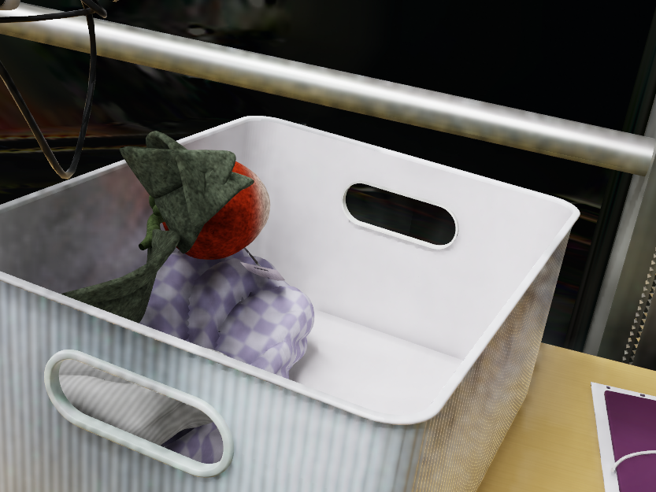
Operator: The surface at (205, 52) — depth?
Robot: ~95.3 cm
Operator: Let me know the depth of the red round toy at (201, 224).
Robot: ~61.0 cm
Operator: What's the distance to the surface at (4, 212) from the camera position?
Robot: ~57.5 cm
